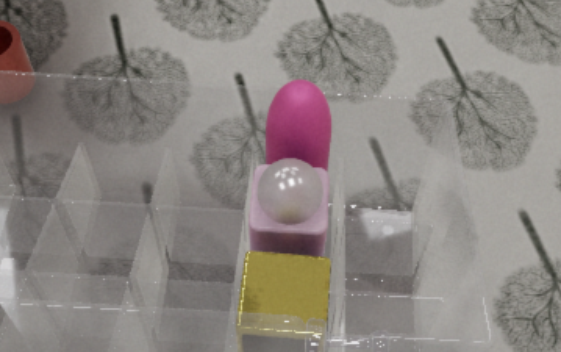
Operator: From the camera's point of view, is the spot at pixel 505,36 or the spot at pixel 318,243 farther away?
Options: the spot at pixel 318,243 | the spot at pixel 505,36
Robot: the spot at pixel 505,36
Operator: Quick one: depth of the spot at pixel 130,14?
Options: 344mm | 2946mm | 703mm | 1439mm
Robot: 344mm
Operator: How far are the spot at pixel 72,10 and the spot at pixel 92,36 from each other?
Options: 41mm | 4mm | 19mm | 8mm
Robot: 19mm
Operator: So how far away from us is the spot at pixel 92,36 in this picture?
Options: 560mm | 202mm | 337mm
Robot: 337mm
